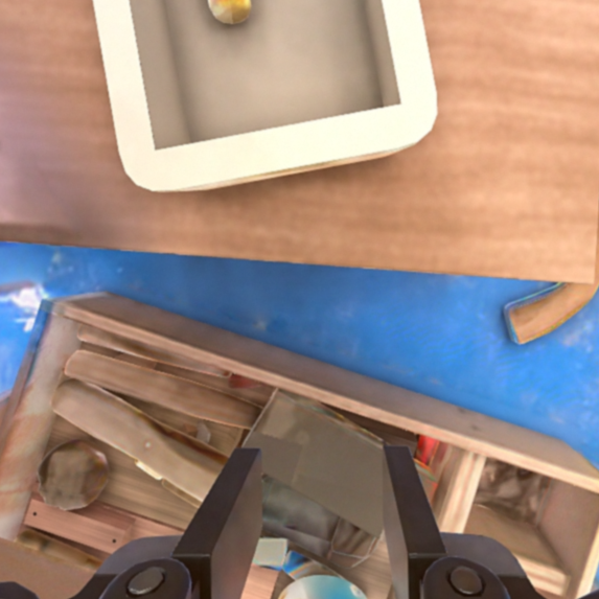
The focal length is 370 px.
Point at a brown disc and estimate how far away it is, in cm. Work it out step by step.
Pixel: (70, 471)
Endpoints: (62, 443), (83, 506)
Size in the image = √((83 - 62)² + (506 - 443)²) = 66 px
Real size ≈ 5.7 cm
Depth = focal length · real size / size in the image = 370 · 5.7 / 66 = 32.0 cm
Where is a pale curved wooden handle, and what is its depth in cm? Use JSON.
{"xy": [91, 411], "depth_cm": 29.3}
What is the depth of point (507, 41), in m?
0.17
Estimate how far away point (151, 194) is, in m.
0.17
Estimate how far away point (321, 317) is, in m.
0.37
